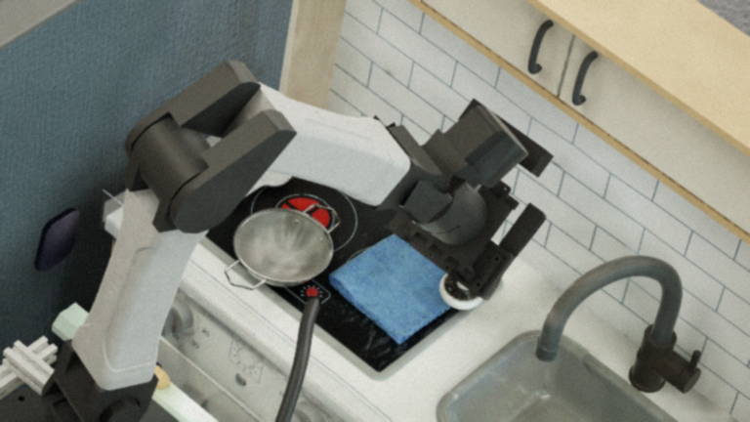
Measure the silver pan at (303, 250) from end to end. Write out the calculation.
Actual span ≈ 9.9 cm
Opposite edges: (234, 251), (332, 242)
Span in the image = √((332 − 234)² + (251 − 242)²) = 98 px
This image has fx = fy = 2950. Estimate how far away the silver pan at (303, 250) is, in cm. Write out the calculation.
Distance = focal length × actual span / span in the image = 2950 × 9.9 / 98 = 298.0 cm
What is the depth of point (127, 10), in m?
2.900
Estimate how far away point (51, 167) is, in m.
2.966
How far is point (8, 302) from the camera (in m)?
3.063
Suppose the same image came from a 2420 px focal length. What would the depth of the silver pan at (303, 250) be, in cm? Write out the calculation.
Distance = focal length × actual span / span in the image = 2420 × 9.9 / 98 = 244.5 cm
